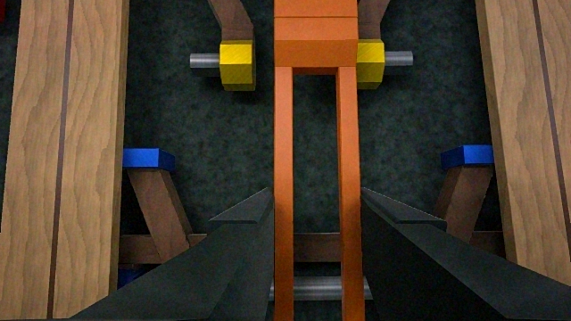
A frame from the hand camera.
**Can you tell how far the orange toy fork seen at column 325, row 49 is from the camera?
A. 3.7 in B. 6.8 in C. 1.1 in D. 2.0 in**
A

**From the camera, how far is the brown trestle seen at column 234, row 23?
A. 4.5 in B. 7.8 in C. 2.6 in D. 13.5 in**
A

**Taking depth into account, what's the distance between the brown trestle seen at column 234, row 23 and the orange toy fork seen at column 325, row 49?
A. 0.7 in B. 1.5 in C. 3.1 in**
B

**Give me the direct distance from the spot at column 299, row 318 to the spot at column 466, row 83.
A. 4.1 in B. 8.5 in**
A

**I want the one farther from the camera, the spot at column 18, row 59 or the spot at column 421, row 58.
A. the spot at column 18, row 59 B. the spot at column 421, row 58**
B

